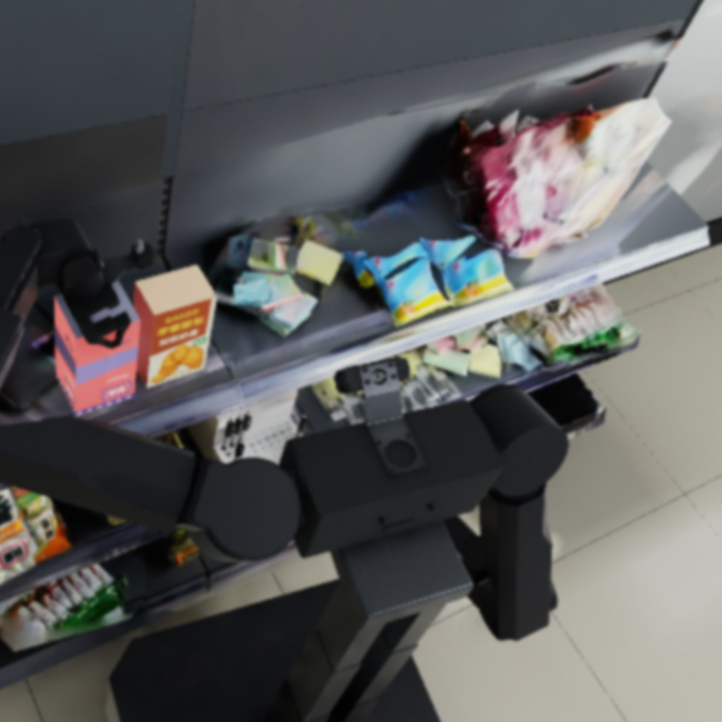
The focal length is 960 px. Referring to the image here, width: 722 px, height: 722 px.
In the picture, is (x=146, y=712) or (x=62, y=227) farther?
(x=146, y=712)

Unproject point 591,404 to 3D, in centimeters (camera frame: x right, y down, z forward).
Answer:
(63.0, 12.1, 266.0)

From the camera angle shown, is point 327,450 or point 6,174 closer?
point 327,450

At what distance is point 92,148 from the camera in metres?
1.475

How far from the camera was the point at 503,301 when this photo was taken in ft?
6.275

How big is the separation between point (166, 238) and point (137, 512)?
74.7 centimetres

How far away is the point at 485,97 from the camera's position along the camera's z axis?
6.275 feet

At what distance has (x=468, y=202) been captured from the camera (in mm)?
1949

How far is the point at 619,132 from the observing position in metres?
2.065

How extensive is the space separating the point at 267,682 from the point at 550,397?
1139mm

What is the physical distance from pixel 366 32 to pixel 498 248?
0.556m

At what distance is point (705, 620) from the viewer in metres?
2.543

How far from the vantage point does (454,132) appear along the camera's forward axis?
6.395 feet

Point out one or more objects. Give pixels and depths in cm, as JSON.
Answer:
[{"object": "baked bread box", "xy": [183, 352], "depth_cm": 155.3}, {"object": "snack bag", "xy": [505, 202], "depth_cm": 193.8}]

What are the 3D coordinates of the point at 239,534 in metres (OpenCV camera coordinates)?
(-0.140, 0.201, 1.111)

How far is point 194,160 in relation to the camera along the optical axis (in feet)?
5.297

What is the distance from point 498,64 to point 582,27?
199mm

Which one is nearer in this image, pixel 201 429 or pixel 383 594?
pixel 383 594
